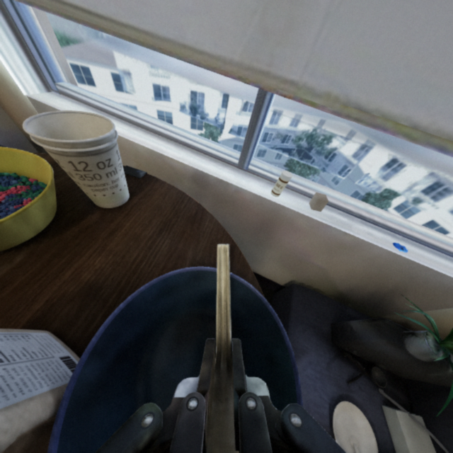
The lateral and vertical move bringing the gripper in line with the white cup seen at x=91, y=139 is 6.3 inches left and 7.8 inches up.
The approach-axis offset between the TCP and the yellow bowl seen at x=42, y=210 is 3.3 inches.
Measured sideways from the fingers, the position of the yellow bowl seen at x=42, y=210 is 9.5 inches left.
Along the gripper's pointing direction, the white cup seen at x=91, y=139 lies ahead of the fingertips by 2.7 inches.
